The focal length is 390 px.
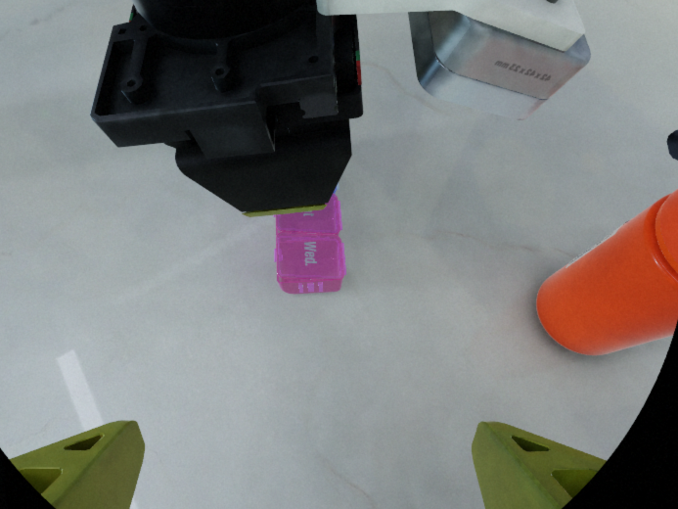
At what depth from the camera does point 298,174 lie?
0.140 meters

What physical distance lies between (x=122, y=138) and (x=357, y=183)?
19.4cm

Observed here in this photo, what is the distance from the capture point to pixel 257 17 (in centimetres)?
9.7

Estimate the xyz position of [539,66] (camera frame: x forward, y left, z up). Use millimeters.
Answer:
(111, -53, 50)

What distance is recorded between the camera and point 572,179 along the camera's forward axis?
0.284 m

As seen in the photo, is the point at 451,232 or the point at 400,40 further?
the point at 400,40

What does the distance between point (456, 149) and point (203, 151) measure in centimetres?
23.0

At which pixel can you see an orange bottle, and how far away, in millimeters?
[619, 272], 173 millimeters

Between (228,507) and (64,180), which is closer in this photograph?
(228,507)

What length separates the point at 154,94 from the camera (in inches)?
3.89

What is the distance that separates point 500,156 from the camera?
0.291m

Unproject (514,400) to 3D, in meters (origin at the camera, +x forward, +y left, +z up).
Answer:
(0.220, -0.097, -0.082)

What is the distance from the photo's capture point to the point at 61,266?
0.800ft

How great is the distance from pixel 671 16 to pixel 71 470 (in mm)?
502

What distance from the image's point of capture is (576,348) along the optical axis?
8.74 inches

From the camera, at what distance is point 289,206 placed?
0.159 metres

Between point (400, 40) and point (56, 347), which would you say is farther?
point (400, 40)

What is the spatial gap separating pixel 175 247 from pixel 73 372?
9.5 centimetres
